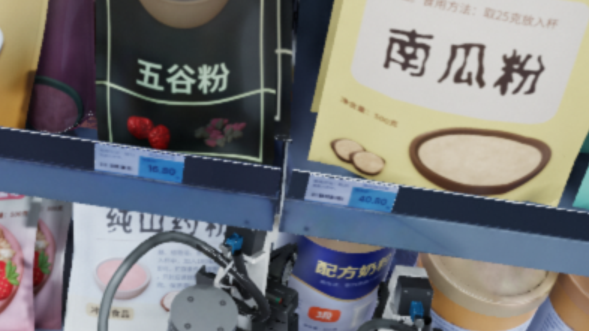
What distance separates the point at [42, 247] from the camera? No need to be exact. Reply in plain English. Looks like 43in.
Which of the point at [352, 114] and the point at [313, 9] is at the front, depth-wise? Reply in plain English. It's the point at [352, 114].
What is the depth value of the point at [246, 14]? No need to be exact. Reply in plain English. About 32in from the camera.
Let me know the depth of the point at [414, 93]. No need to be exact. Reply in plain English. The point at [414, 93] sits about 34in away.
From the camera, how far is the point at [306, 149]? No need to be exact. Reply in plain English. 37in.
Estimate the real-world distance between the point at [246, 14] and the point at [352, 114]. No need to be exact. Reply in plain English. I get 5in.
